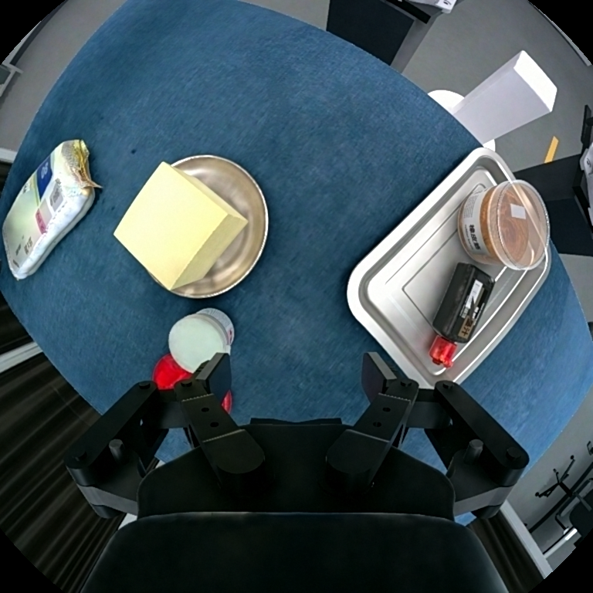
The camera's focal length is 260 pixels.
### how far is it the small white jar at (220, 316) to pixel (358, 410)
Approx. 18 cm.

### How far away does the small white jar at (220, 316) sit from the point where this was shot?
Approx. 24 cm.

### Estimate how far from the lens the clear plastic jar at (476, 201) is.
Approx. 19 cm.

### Tell me the distance from the viewpoint to the small black ink bottle at (453, 316).
Approx. 21 cm.

### Looking at this photo, is the pale yellow cube at (176, 228) farther from the camera than pixel (35, 315)? Return a boolean.
False

### How big is the depth gap between pixel (152, 351) and pixel (177, 211)?
Approx. 9 cm.

### Which has the lower depth value, pixel (358, 410) or pixel (320, 113)?
Pixel (320, 113).

